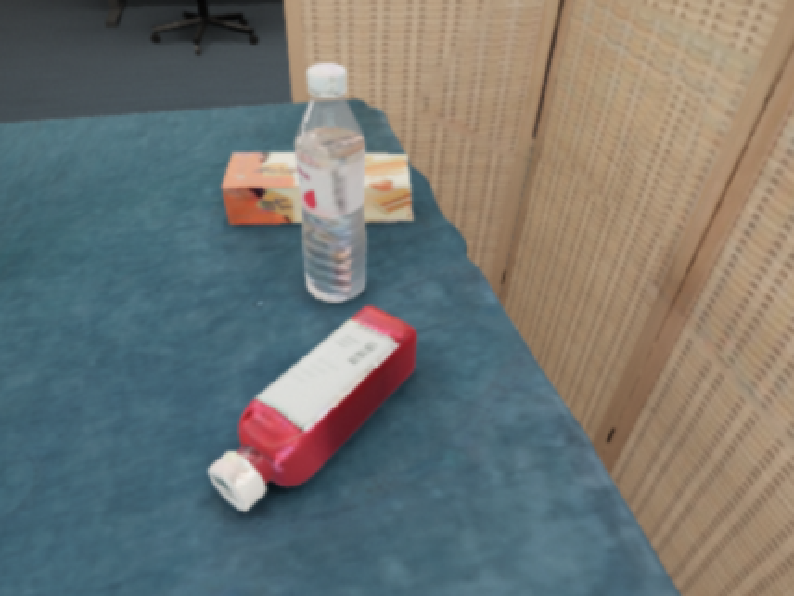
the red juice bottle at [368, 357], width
7.2 cm
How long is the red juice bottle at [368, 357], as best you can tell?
16.7 cm
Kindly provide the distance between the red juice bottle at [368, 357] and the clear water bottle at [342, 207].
14.7 cm
